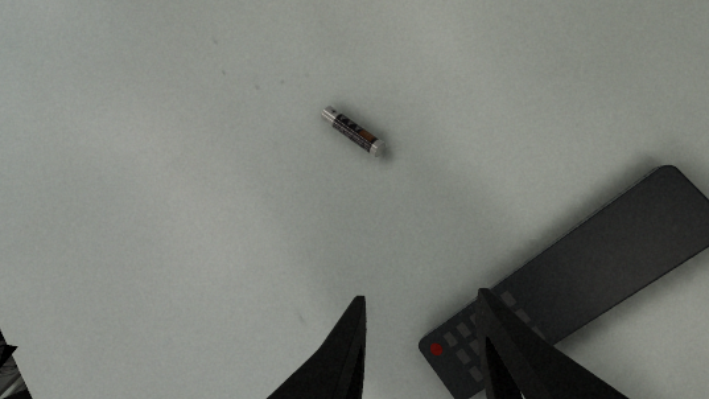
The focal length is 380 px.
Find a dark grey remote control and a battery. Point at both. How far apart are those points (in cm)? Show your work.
Dark grey remote control: at (615, 264), depth ≈ 17.2 cm
Battery: at (365, 139), depth ≈ 21.8 cm
Offset across the image ≈ 13.4 cm
Depth offset = 21.8 - 17.2 = 4.6 cm
Straight-line distance = sqrt(offset across the image^2 + depth offset^2) = sqrt(13.4^2 + 4.6^2) = 14.2 cm
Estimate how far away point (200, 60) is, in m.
0.27
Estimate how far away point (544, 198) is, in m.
0.20
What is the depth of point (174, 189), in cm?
28.3
